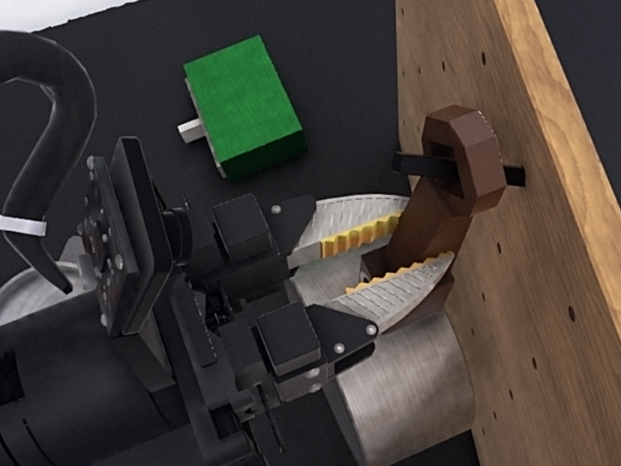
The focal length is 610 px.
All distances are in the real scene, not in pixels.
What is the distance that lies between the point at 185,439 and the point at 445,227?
0.352 metres

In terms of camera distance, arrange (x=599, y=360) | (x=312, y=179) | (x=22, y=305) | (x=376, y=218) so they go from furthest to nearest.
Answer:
(x=312, y=179)
(x=22, y=305)
(x=376, y=218)
(x=599, y=360)

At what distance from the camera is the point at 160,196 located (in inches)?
8.72

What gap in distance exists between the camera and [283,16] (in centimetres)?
66.4

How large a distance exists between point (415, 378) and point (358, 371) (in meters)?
0.027

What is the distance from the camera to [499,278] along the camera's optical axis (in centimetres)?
26.6

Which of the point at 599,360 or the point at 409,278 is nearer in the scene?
the point at 599,360

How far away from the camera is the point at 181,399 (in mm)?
196

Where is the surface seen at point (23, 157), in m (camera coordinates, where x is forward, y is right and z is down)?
(0.631, -0.293, -0.076)

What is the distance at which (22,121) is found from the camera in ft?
2.144

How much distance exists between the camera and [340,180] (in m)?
0.565

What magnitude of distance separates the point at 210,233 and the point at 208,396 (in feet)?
0.175

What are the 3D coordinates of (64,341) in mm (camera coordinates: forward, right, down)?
(192, -77, 34)

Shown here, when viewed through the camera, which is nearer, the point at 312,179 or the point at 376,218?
the point at 376,218

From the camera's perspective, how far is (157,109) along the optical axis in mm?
633

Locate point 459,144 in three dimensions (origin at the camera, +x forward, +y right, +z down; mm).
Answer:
(175, 42, -25)

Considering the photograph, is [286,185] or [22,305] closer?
[22,305]

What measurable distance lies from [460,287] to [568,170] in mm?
217

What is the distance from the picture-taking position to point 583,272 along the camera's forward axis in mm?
166

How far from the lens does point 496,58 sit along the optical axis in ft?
0.690

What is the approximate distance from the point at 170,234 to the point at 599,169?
117 millimetres

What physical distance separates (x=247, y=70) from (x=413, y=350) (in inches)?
15.33

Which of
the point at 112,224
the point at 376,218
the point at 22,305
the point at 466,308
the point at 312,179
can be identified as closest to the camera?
the point at 112,224
